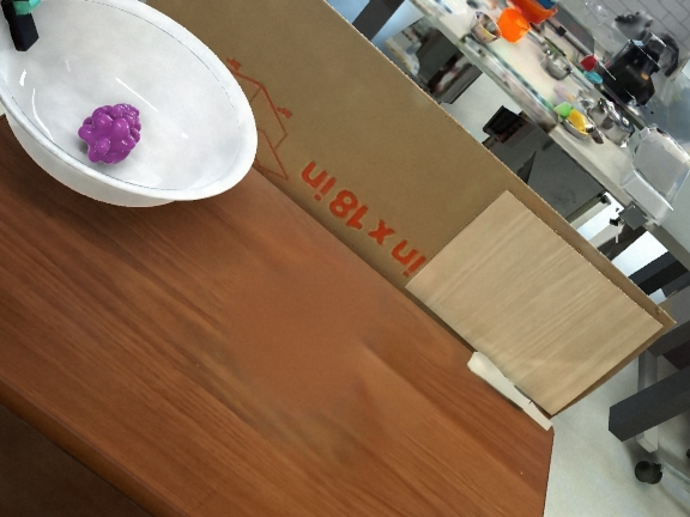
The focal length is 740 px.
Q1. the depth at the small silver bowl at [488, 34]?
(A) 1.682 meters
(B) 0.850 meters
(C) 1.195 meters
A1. A

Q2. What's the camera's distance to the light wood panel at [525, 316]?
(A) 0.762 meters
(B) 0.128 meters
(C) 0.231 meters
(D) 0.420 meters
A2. A

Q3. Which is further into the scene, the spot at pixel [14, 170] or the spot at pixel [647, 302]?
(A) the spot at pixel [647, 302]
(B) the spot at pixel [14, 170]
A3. A

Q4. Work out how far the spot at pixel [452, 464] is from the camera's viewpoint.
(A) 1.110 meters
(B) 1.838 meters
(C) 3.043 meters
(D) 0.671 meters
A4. D

